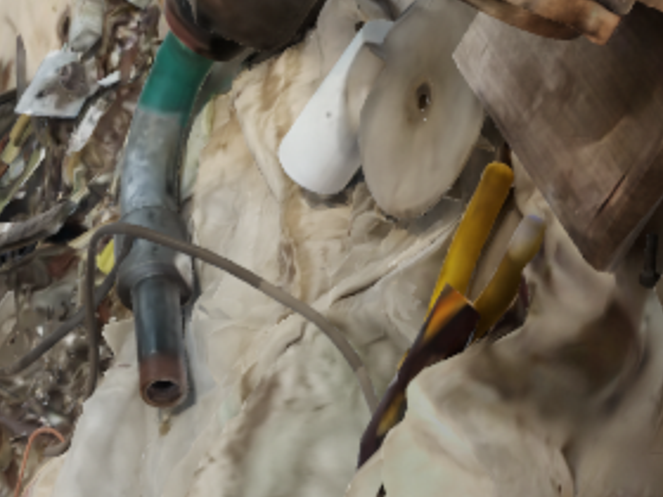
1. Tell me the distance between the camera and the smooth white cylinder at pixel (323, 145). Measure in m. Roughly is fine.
1.5 meters.
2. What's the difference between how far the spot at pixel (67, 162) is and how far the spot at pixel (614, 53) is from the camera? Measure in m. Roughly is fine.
0.4 meters.
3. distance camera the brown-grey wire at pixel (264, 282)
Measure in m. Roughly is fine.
1.5 meters.
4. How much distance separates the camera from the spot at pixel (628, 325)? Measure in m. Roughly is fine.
1.3 meters.
